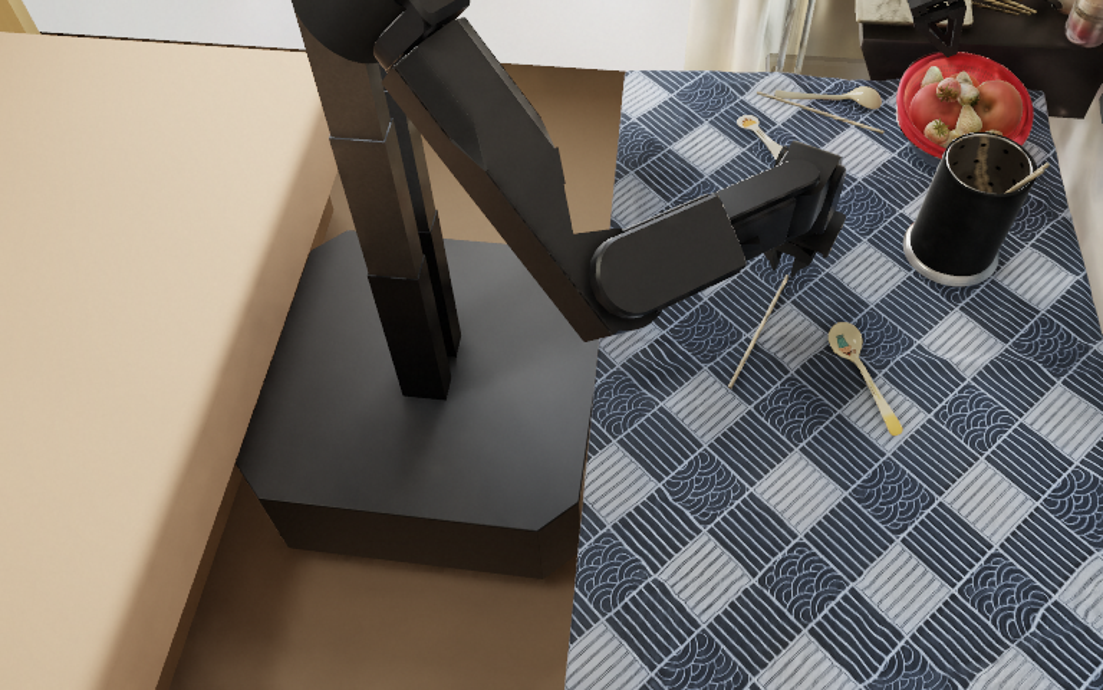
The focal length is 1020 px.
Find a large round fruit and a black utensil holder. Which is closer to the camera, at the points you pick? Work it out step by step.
Large round fruit: pixel (993, 98), depth ≈ 138.4 cm
Black utensil holder: pixel (980, 222), depth ≈ 123.8 cm
Compare the depths: 123.8 < 138.4
Closer to the camera: black utensil holder
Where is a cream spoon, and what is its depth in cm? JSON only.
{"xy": [872, 102], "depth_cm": 151.1}
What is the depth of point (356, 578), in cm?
192.5
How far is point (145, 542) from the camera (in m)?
1.50
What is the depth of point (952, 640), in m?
1.07
